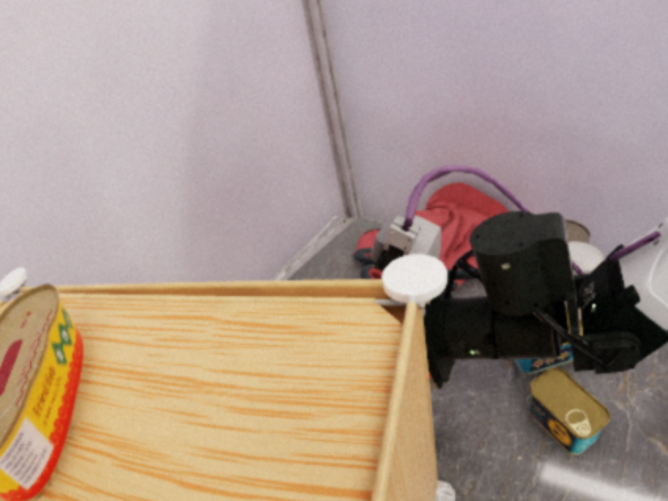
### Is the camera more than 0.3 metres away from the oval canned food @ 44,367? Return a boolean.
false

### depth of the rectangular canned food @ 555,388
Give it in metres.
0.440 metres

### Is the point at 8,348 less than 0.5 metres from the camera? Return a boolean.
true

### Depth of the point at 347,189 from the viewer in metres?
0.941 metres

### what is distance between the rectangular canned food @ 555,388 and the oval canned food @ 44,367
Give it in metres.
0.488 metres

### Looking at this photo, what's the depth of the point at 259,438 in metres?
0.191 metres

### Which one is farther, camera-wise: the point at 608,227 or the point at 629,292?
the point at 608,227

